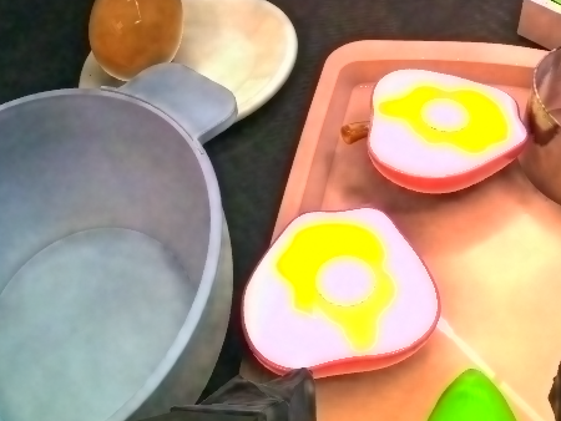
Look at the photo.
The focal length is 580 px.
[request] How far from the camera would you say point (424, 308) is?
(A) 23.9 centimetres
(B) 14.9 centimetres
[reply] (B)
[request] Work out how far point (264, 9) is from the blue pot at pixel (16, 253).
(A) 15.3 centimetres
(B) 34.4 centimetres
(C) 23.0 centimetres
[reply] (A)
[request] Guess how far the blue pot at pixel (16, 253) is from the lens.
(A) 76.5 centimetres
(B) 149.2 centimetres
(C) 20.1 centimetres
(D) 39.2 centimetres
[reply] (C)
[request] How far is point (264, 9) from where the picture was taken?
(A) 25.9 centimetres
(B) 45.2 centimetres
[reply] (A)
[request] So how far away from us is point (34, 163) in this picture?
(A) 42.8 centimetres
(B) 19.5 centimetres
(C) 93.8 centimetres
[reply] (B)
